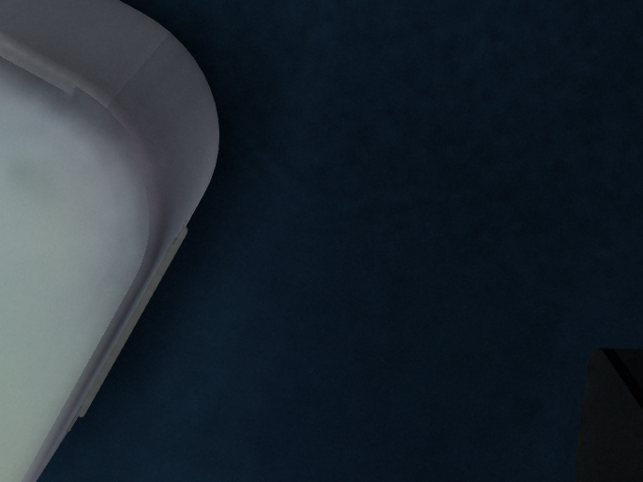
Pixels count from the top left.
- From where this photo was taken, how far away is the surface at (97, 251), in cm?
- 25.5cm.
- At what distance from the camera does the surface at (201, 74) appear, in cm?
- 33.5cm.
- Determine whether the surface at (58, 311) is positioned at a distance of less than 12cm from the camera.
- No.
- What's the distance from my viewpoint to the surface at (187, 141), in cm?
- 29.4cm.
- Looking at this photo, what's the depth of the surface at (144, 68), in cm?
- 28.8cm.
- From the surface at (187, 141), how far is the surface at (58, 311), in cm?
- 6.0cm.
